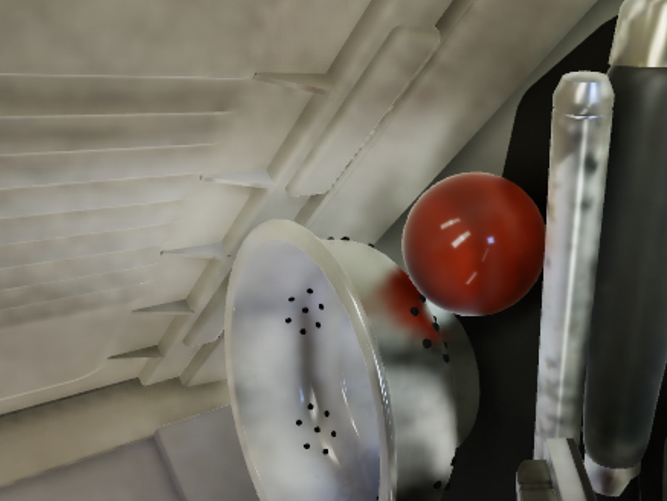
* **offset from gripper axis to point (92, 361):** Left by 17 centimeters, then up by 0 centimeters.
* **the red ball near (483, 243) L/R of the gripper:** Left.
* **EE vertical move in image to aim at the red ball near (483, 243):** Up.
